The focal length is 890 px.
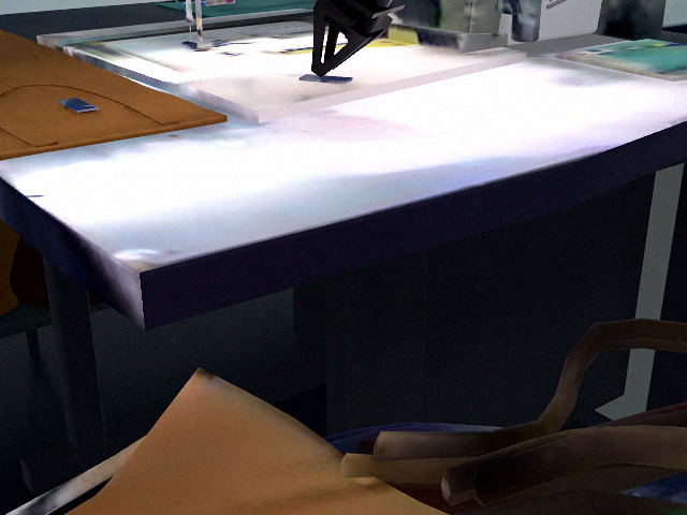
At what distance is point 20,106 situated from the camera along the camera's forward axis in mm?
929

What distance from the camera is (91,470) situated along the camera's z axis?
0.491 meters

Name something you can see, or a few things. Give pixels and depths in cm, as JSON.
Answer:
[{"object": "small teal mat", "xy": [643, 53], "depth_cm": 121.8}]

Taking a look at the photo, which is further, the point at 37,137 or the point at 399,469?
the point at 37,137

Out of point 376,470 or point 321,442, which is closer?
point 376,470

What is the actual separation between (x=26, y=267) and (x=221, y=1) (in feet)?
2.304

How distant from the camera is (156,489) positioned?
1.408 ft

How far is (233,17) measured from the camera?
1.470 metres

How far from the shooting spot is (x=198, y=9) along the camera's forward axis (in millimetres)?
1185

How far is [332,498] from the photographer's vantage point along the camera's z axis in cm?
41.6

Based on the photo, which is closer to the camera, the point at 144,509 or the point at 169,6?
the point at 144,509

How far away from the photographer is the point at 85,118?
0.887 m

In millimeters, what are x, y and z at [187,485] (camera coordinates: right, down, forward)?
(-75, 110, 431)

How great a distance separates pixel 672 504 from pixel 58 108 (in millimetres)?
722

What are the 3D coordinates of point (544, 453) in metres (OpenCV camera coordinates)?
(0.095, 0.093, 0.424)

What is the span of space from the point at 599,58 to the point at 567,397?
806 mm

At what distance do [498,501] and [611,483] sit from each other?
6.7cm

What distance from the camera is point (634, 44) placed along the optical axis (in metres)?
1.280
